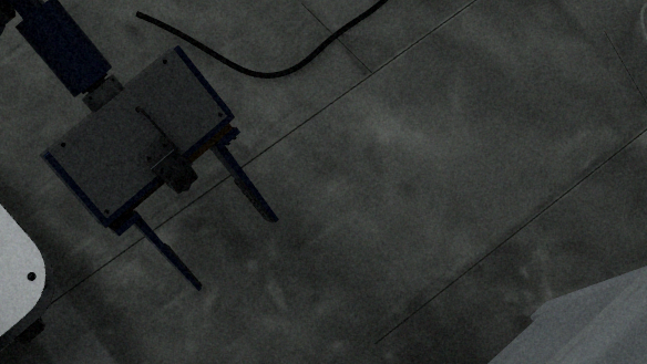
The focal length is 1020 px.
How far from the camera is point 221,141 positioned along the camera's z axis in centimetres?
92.7

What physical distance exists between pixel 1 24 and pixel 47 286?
71.4cm

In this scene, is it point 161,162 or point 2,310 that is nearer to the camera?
point 161,162

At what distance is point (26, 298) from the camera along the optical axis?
142.7 centimetres

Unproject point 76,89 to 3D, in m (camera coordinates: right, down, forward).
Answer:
(-0.215, -0.081, 0.886)

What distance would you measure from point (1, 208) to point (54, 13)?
2.136 ft

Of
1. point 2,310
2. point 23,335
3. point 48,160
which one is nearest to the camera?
point 48,160

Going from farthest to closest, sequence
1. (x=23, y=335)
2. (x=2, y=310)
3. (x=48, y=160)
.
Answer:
1. (x=23, y=335)
2. (x=2, y=310)
3. (x=48, y=160)

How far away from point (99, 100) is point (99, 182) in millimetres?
72

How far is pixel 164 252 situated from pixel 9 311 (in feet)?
1.951

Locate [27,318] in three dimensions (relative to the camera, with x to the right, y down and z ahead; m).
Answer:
(-0.439, 0.202, 1.501)

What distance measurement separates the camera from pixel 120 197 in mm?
894

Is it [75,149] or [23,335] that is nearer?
[75,149]

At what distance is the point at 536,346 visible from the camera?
145.1 centimetres

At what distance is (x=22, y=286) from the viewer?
143.0 cm

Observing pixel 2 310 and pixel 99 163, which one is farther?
pixel 2 310

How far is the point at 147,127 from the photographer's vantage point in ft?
2.954

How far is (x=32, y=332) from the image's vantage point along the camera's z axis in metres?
1.647

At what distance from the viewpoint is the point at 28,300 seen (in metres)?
1.426

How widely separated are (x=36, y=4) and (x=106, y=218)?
0.633 ft

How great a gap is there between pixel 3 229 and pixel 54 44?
64.4 cm

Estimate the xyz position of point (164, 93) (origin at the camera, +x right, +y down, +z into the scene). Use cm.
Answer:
(-14.1, -7.9, 90.4)

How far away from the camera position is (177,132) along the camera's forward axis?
91.0 centimetres
